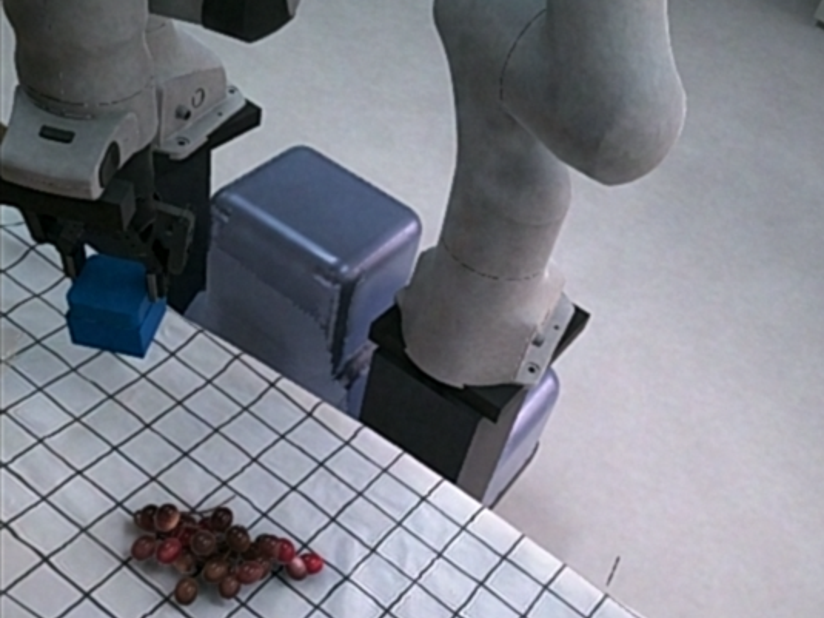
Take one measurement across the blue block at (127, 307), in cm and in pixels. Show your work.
True size ≈ 8.8 cm
Edges: (66, 294), (164, 315)
Size in pixels = √((164 − 66)² + (315 − 294)²) = 100 px
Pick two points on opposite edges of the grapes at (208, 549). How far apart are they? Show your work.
True size ≈ 12.7 cm
Edges: (132, 558), (290, 541)
Size in pixels = √((290 − 132)² + (558 − 541)²) = 159 px
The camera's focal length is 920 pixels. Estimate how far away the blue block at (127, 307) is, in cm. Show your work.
Distance from the camera = focal length × true size ÷ size in pixels = 920 × 8.8 ÷ 100 = 81.0 cm
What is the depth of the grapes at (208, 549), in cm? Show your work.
Distance from the camera = focal length × true size ÷ size in pixels = 920 × 12.7 ÷ 159 = 73.5 cm
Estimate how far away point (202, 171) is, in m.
1.166
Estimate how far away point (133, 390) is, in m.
0.877
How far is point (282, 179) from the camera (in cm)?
109.6
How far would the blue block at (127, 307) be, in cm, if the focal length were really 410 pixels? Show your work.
Distance from the camera = focal length × true size ÷ size in pixels = 410 × 8.8 ÷ 100 = 36.1 cm
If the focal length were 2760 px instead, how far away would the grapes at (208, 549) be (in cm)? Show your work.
Distance from the camera = focal length × true size ÷ size in pixels = 2760 × 12.7 ÷ 159 = 220.5 cm
